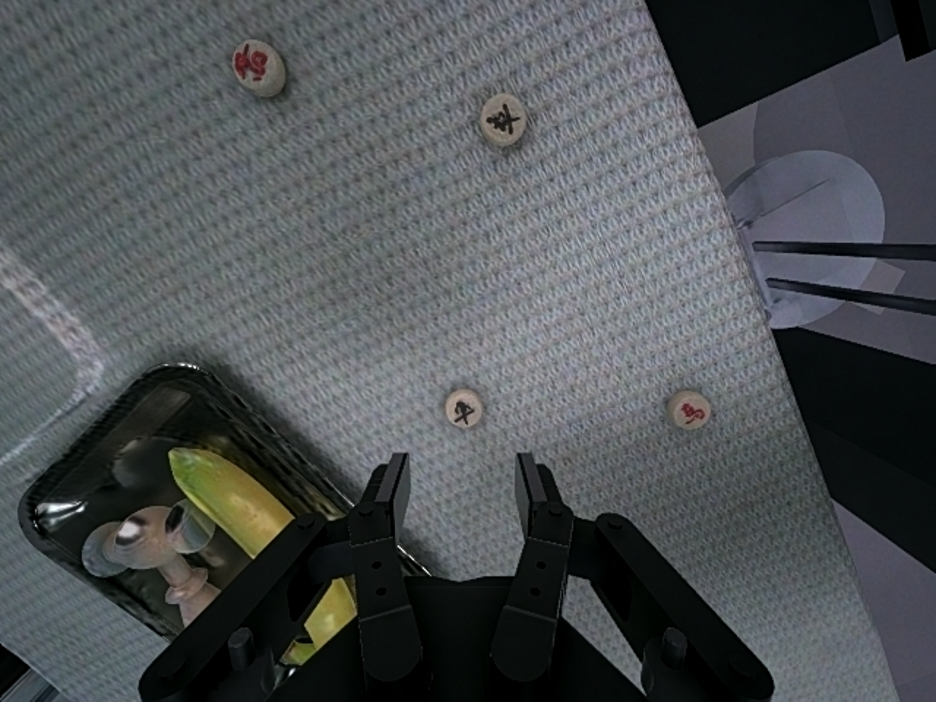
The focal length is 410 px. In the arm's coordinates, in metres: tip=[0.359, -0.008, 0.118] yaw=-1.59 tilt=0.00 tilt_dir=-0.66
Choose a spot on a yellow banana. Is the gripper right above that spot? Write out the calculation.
Yellow banana: at (233, 503)
Going straight down, the gripper lands at: (463, 400)
Offset right in the image ≈ -0.147 m
Offset up in the image ≈ -0.062 m
Image right, in the arm's axes = (cos(yaw), sin(yaw)) = (cos(-1.59), sin(-1.59)) = (-0.019, -1.000)
Image up, in the arm's axes = (-sin(yaw), cos(yaw)) = (1.000, -0.019)
Move = offset right · image right + offset up · image up = -0.147 · (-0.019, -1.000) + (-0.062) · (1.000, -0.019) = (-0.059, 0.148) m
Goal = tip + move = (0.359, -0.008) + (-0.059, 0.148) = (0.300, 0.140) m
Length of the move = √((-0.059)² + 0.148²) = 0.159 m
Lined up (within 0.02 m)? 0.159 ≥ 0.02, so no
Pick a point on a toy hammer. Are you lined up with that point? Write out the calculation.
Toy hammer: at (142, 540)
Going straight down, the gripper lands at: (463, 400)
Offset right in the image ≈ -0.204 m
Offset up in the image ≈ -0.084 m
Image right, in the arm's axes = (cos(yaw), sin(yaw)) = (cos(-1.59), sin(-1.59)) = (-0.019, -1.000)
Image up, in the arm's axes = (-sin(yaw), cos(yaw)) = (1.000, -0.019)
Move = offset right · image right + offset up · image up = -0.204 · (-0.019, -1.000) + (-0.084) · (1.000, -0.019) = (-0.080, 0.206) m
Goal = tip + move = (0.359, -0.008) + (-0.080, 0.206) = (0.279, 0.198) m
Length of the move = √((-0.080)² + 0.206²) = 0.221 m
Lined up (within 0.02 m)? 0.221 ≥ 0.02, so no
